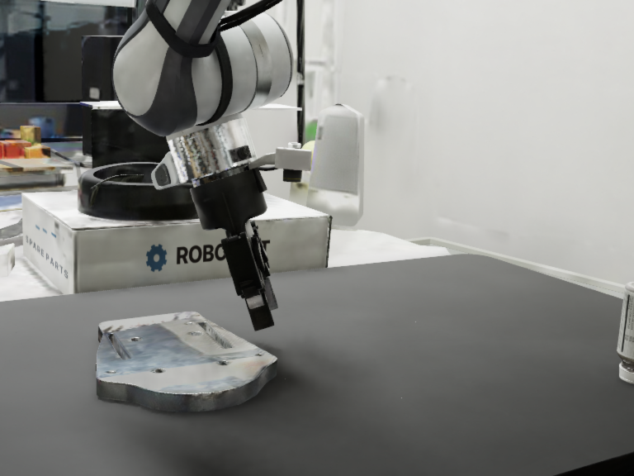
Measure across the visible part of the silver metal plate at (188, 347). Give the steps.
Real size ~ 18.7 cm
Edges: (95, 361), (277, 361)
Apparent size = 277 - 95 = 182 px
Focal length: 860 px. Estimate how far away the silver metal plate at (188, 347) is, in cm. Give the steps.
Depth = focal length * real size / apparent size = 860 * 18.7 / 182 = 88.4 cm
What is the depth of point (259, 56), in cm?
80.7
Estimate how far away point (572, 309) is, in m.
1.222
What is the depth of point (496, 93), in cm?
247.3
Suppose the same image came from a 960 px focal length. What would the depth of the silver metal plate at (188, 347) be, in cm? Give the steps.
Depth = focal length * real size / apparent size = 960 * 18.7 / 182 = 98.6 cm
